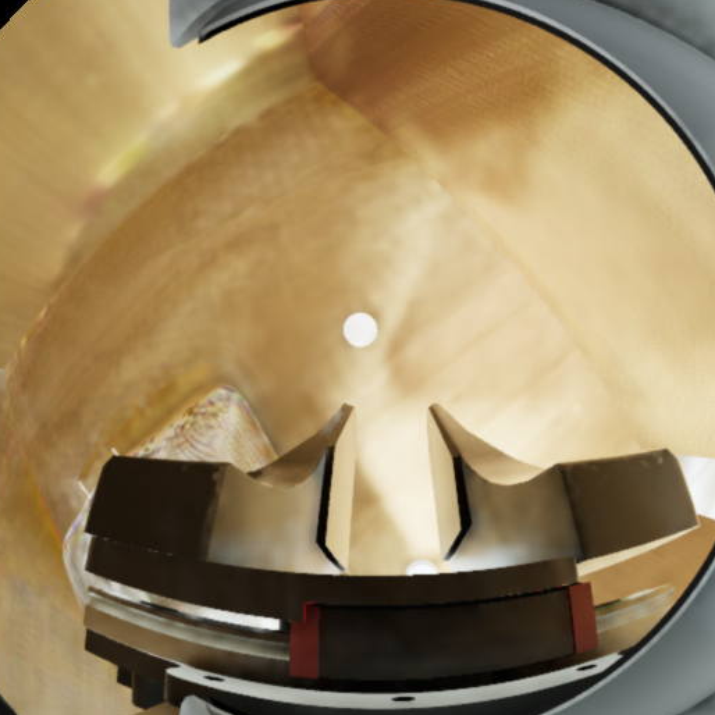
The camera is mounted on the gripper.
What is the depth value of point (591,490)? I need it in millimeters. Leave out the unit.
32
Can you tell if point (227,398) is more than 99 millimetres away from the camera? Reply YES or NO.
YES
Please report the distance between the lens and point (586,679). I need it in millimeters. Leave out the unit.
18
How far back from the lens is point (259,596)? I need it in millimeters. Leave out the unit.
28
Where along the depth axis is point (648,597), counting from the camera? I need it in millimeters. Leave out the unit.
26
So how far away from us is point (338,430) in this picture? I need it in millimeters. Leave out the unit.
112
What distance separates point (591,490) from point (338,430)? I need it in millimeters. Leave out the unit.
87
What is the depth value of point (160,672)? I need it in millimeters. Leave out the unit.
26
